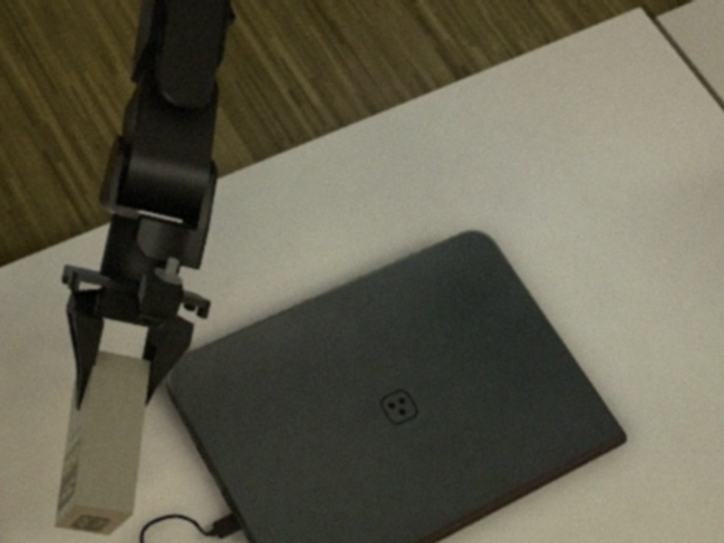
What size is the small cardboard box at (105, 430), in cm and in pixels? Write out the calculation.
Real span ≈ 13.1 cm
Endpoints: (92, 531), (116, 354)
Span in the image = √((116 - 92)² + (531 - 354)²) = 179 px
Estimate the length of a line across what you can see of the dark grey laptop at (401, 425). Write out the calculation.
Real span ≈ 24.5 cm
Endpoints: (330, 289), (458, 532)
Span in the image = √((458 - 330)² + (532 - 289)²) = 275 px
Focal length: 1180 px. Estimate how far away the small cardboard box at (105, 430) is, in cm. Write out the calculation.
Depth = focal length · real span / span in the image = 1180 · 13.1 / 179 = 86.4 cm
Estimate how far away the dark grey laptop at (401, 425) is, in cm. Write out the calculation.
Depth = focal length · real span / span in the image = 1180 · 24.5 / 275 = 105.1 cm
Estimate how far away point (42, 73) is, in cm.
216.4
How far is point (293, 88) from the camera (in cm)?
221.4
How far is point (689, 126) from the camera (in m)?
1.227
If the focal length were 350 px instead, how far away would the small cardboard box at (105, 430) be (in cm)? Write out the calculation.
Depth = focal length · real span / span in the image = 350 · 13.1 / 179 = 25.6 cm
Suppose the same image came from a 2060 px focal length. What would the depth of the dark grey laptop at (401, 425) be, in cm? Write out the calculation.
Depth = focal length · real span / span in the image = 2060 · 24.5 / 275 = 183.5 cm
